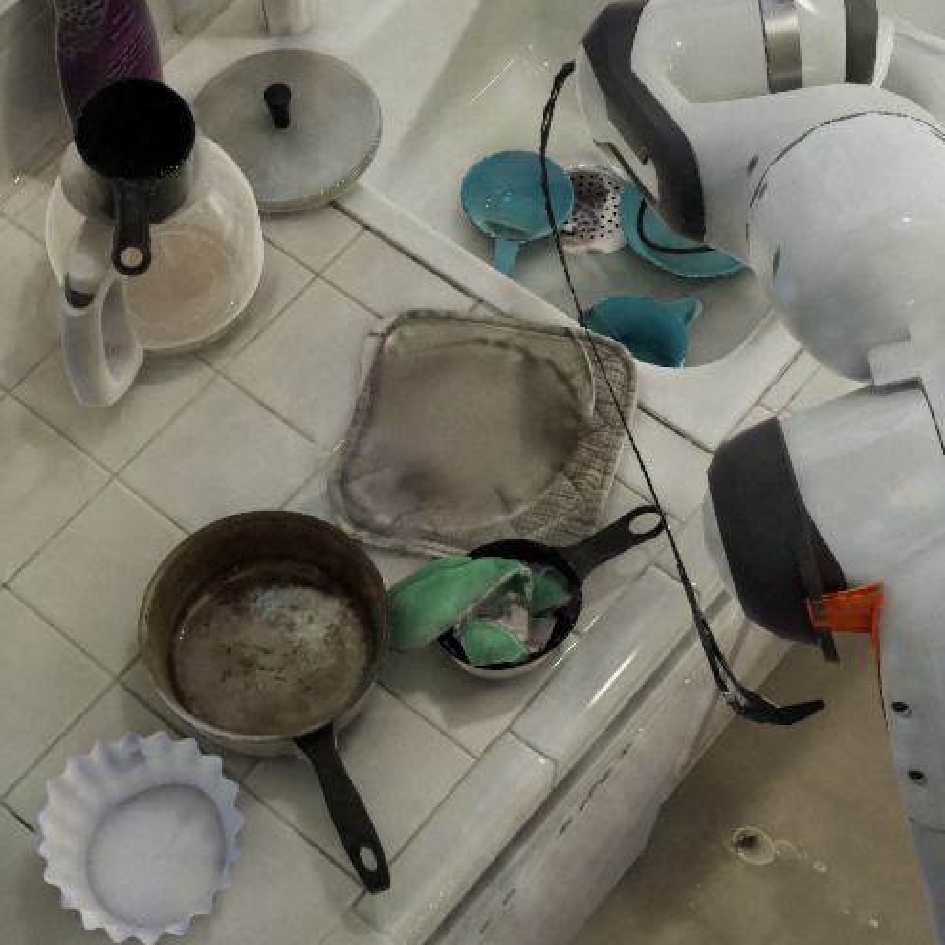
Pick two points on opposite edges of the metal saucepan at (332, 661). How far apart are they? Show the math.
Physical size ~ 13.4 cm
Endpoints: (248, 753), (389, 600)
Size in the image = sqrt((389 - 248)**2 + (753 - 600)**2) = 208 px
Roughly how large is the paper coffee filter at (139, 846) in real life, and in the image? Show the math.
Physical size ~ 12.4 cm
Endpoints: (139, 736), (139, 939)
Size in the image = 939 - 736 = 203 px
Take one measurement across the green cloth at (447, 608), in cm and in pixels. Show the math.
Physical size ~ 11.1 cm
Endpoints: (390, 606), (552, 614)
Size in the image = sqrt((552 - 390)**2 + (614 - 606)**2) = 162 px
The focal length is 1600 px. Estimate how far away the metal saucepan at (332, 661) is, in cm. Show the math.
Depth = focal length * physical size / size in the image = 1600 * 13.4 / 208 = 103.1 cm
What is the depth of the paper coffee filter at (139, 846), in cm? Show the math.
Depth = focal length * physical size / size in the image = 1600 * 12.4 / 203 = 97.7 cm
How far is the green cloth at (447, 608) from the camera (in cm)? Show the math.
Depth = focal length * physical size / size in the image = 1600 * 11.1 / 162 = 109.6 cm
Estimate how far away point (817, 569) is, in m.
0.70
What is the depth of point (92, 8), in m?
1.12
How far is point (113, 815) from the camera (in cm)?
104.0
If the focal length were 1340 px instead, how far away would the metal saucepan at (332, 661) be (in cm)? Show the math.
Depth = focal length * physical size / size in the image = 1340 * 13.4 / 208 = 86.3 cm
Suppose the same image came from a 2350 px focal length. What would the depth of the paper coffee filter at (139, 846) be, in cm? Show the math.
Depth = focal length * physical size / size in the image = 2350 * 12.4 / 203 = 143.5 cm
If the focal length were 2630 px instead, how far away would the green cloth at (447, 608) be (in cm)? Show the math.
Depth = focal length * physical size / size in the image = 2630 * 11.1 / 162 = 180.2 cm
